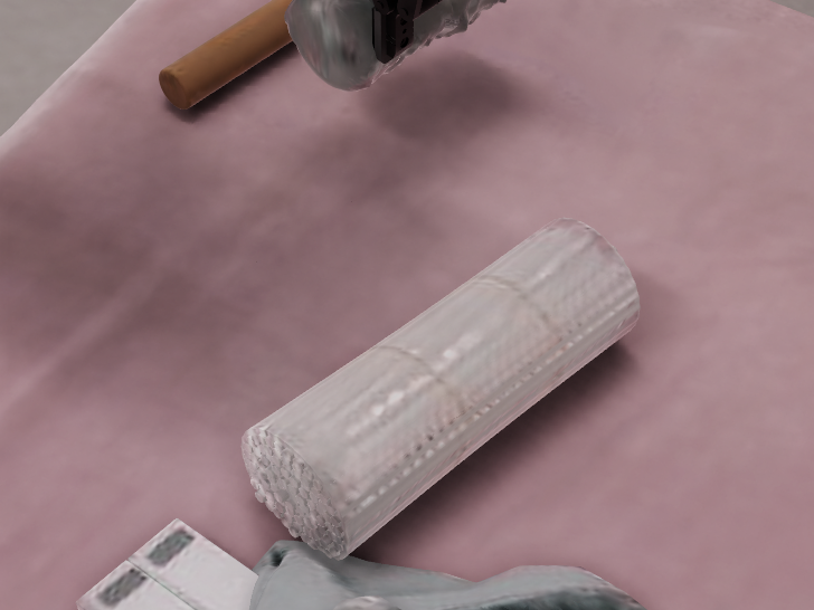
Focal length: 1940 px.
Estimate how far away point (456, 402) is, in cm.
96.1
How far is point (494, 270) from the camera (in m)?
1.010
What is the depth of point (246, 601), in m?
0.918
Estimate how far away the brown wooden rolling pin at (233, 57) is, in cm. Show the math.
True size ≈ 2.6 cm
Opposite edges: (219, 33), (243, 72)
Apparent size = √((243 - 219)² + (72 - 33)²) = 46 px
Depth = focal length · true size / apparent size = 1940 · 2.6 / 46 = 109.7 cm
